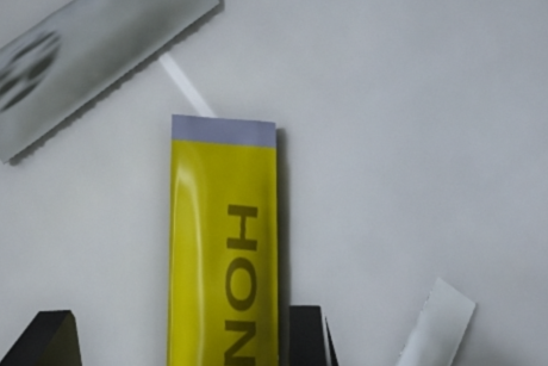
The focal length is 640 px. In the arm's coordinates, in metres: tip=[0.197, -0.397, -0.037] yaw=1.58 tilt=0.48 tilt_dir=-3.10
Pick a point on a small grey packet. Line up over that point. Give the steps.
Small grey packet: pixel (150, 17)
Where the gripper would land: (205, 333)
Offset right in the image ≈ -0.015 m
Offset up in the image ≈ 0.078 m
Image right, in the arm's axes = (cos(yaw), sin(yaw)) = (cos(1.58), sin(1.58)) = (-0.009, 1.000)
Image up, in the arm's axes = (-sin(yaw), cos(yaw)) = (-1.000, -0.009)
Move = offset right · image right + offset up · image up = -0.015 · (-0.009, 1.000) + 0.078 · (-1.000, -0.009) = (-0.078, -0.016) m
Goal = tip + move = (0.197, -0.397) + (-0.078, -0.016) = (0.119, -0.413) m
Length of the move = √((-0.078)² + (-0.016)²) = 0.080 m
Lined up before the move (within 0.02 m)? 0.080 ≥ 0.02, so no
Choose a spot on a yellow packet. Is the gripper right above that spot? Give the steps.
Yellow packet: pixel (212, 205)
Where the gripper would land: (205, 333)
Offset right in the image ≈ 0.001 m
Offset up in the image ≈ 0.030 m
Image right, in the arm's axes = (cos(yaw), sin(yaw)) = (cos(1.58), sin(1.58)) = (-0.009, 1.000)
Image up, in the arm's axes = (-sin(yaw), cos(yaw)) = (-1.000, -0.009)
Move = offset right · image right + offset up · image up = 0.001 · (-0.009, 1.000) + 0.030 · (-1.000, -0.009) = (-0.030, 0.001) m
Goal = tip + move = (0.197, -0.397) + (-0.030, 0.001) = (0.167, -0.396) m
Length of the move = √((-0.030)² + 0.001²) = 0.030 m
Lined up (within 0.02 m)? 0.030 ≥ 0.02, so no
